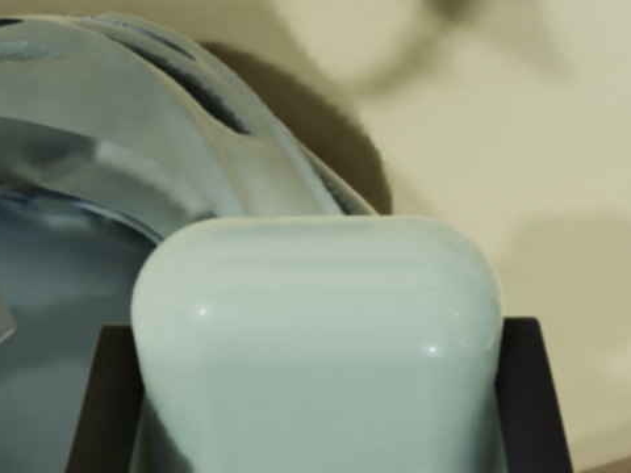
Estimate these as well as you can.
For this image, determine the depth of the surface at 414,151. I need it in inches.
12.6 in
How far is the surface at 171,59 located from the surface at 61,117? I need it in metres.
0.047 m
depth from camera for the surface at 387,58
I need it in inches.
11.8 in
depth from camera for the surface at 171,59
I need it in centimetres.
23.6 cm
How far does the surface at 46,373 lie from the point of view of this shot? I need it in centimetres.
36.0 cm
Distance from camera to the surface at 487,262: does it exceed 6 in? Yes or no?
no
